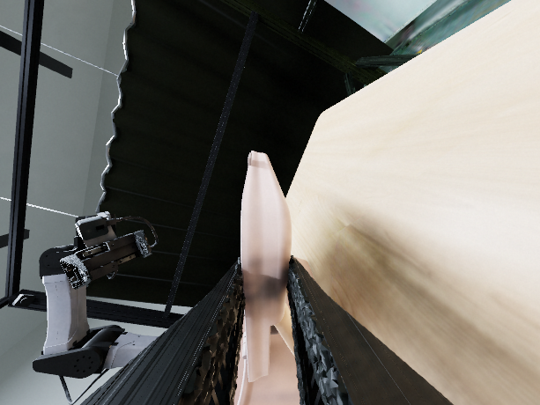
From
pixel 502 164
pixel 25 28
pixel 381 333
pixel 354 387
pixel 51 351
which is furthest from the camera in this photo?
pixel 25 28

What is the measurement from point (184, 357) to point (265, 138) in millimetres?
1563

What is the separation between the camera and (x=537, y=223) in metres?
0.104

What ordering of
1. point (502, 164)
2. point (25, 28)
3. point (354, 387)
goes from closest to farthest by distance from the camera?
1. point (354, 387)
2. point (502, 164)
3. point (25, 28)

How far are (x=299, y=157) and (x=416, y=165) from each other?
1487mm

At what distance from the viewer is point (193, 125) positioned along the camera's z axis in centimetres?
133.9

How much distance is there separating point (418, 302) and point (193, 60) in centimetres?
167.7

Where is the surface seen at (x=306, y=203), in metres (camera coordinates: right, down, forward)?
(0.096, 0.004, 0.437)

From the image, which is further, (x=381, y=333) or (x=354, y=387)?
(x=381, y=333)

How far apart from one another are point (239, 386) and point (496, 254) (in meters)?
0.338

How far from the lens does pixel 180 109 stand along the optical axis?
1.254 metres

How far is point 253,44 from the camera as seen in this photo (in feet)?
4.182

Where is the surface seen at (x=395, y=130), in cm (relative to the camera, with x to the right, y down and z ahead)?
(17.7, -10.1, 23.3)

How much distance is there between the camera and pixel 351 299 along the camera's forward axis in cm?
21.4

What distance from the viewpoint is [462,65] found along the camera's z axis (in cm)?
17.6

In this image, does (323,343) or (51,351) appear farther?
(51,351)

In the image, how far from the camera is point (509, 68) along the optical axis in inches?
5.50

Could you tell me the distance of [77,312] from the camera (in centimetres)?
41.9

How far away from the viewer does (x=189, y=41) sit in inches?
46.39

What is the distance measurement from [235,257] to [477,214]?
1.794 m

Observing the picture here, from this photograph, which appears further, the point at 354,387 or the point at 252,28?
the point at 252,28

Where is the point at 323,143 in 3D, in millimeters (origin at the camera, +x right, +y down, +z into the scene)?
(147, -159, 451)

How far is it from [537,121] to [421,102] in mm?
115
